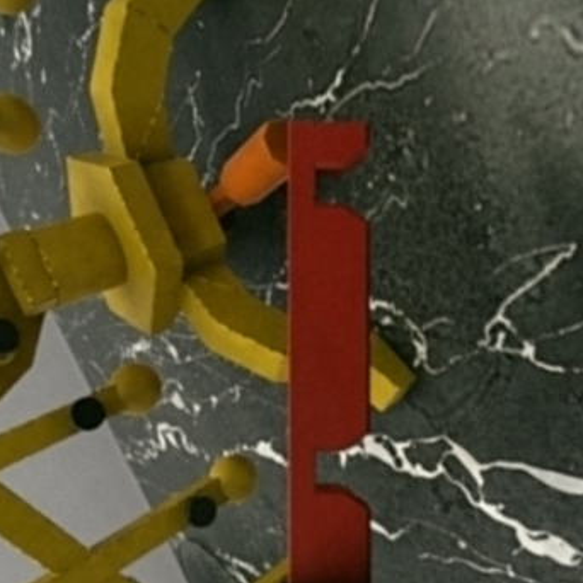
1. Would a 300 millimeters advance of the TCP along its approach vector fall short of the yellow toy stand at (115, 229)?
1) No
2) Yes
1) No
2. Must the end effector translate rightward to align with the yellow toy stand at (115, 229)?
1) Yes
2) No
2) No
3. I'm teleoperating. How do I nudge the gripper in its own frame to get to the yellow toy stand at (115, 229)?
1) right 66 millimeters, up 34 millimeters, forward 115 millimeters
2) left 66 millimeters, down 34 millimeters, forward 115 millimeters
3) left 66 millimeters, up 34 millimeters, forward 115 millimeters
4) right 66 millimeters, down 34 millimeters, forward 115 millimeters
3) left 66 millimeters, up 34 millimeters, forward 115 millimeters
